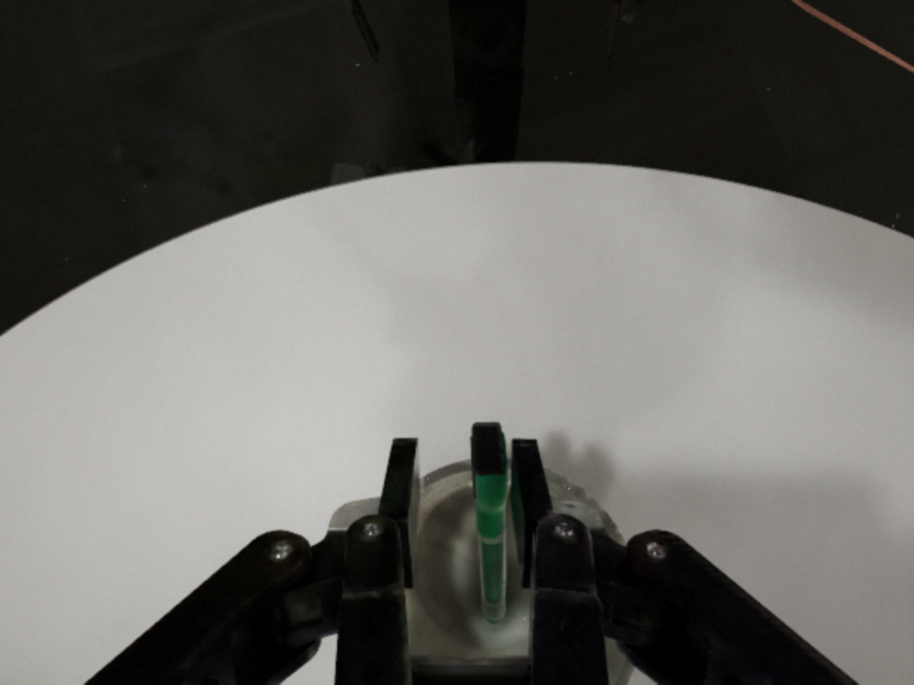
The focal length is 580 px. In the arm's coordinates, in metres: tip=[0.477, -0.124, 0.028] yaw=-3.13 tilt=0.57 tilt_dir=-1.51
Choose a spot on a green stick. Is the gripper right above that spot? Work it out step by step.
Green stick: at (490, 554)
Spot straight below the gripper: (466, 464)
Gap right in the picture ~ 0.009 m
Gap up in the picture ~ -0.033 m
Picture right, in the arm's axes = (cos(yaw), sin(yaw)) = (cos(-3.13), sin(-3.13)) = (-1.000, -0.012)
Picture up, in the arm's axes = (-sin(yaw), cos(yaw)) = (0.012, -1.000)
Move = gap right * picture right + gap up * picture up = 0.009 * (-1.000, -0.012) + (-0.033) * (0.012, -1.000) = (-0.009, 0.033) m
New position = tip + move = (0.477, -0.124) + (-0.009, 0.033) = (0.468, -0.091) m
Distance to move = sqrt((-0.009)**2 + 0.033**2) = 0.034 m
Lined up (within 0.02 m)? 0.034 >= 0.02, so no
